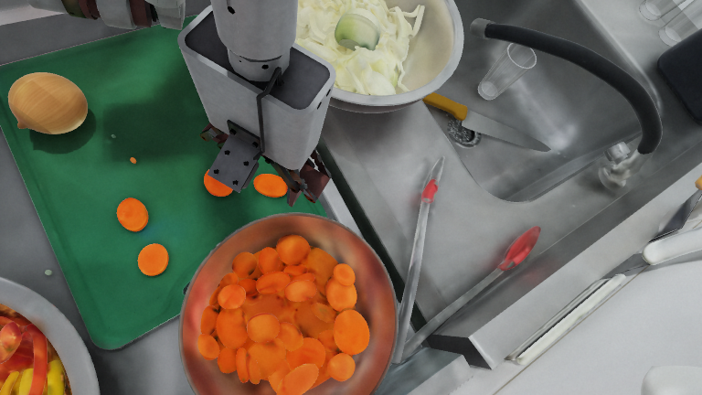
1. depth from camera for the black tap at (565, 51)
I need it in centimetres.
44.3cm
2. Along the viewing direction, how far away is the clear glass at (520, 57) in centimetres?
82.9cm
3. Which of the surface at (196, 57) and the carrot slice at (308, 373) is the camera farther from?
The carrot slice at (308, 373)
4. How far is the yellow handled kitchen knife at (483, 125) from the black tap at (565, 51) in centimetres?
43.2cm
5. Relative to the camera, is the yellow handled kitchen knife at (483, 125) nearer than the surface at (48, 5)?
No
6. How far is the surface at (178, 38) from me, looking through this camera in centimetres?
18.9cm
